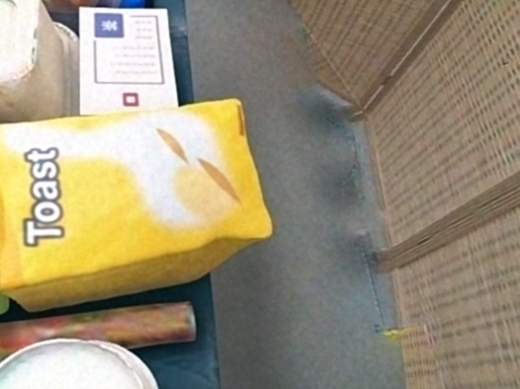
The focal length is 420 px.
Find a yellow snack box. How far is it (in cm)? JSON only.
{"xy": [141, 235], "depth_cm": 22.9}
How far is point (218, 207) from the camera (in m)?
0.236
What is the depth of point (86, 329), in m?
0.248
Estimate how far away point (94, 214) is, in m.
0.231
